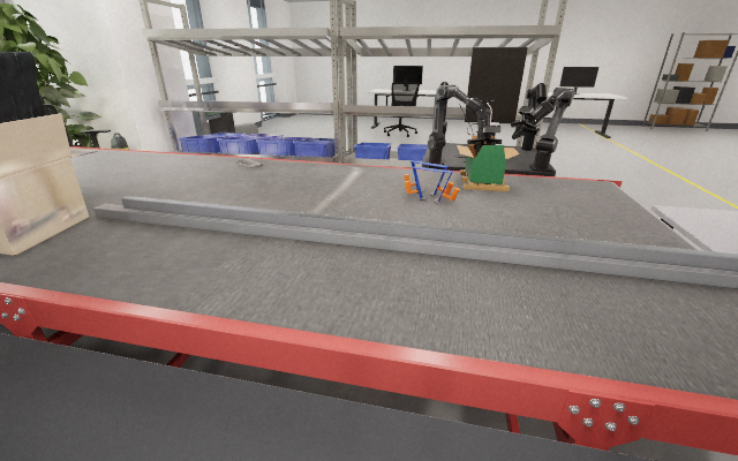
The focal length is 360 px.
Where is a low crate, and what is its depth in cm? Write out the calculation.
Pixel: (384, 148)
Opposite edges: (355, 150), (389, 151)
Size in pixels = sqrt((389 - 355)^2 + (151 - 150)^2) = 34 px
Actual size: about 36.8 cm
Distance from the camera = focal length * actual size / size in pixels = 360 * 36.8 / 34 = 389.6 cm
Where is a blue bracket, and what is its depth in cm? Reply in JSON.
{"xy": [408, 190], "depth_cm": 153.6}
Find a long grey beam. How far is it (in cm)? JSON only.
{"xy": [313, 223], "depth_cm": 116.6}
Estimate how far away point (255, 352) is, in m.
0.803
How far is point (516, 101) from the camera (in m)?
2.148
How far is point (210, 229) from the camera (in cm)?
124.4
